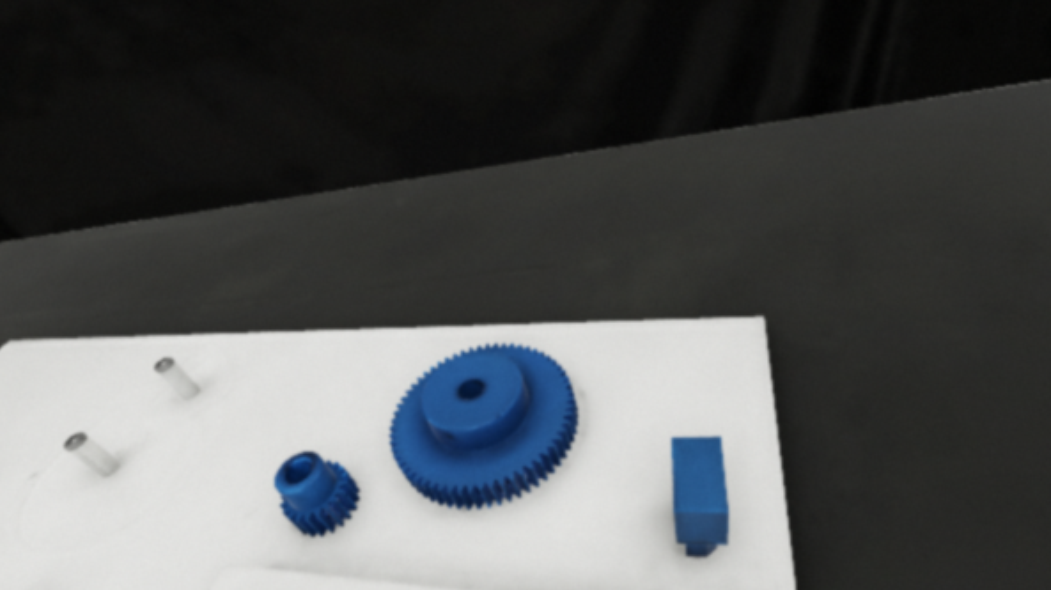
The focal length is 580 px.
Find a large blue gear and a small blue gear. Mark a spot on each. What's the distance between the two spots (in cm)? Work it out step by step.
Large blue gear: pixel (506, 410), depth ≈ 17.3 cm
Small blue gear: pixel (328, 498), depth ≈ 17.7 cm
Difference in the image plane ≈ 6.1 cm
Depth difference = 17.7 - 17.3 = 0.4 cm
Total distance = sqrt(difference in the image plane^2 + depth difference^2) = sqrt(6.1^2 + 0.4^2) = 6.1 cm
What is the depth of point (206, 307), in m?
0.307
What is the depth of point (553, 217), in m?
0.295
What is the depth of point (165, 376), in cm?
23.3
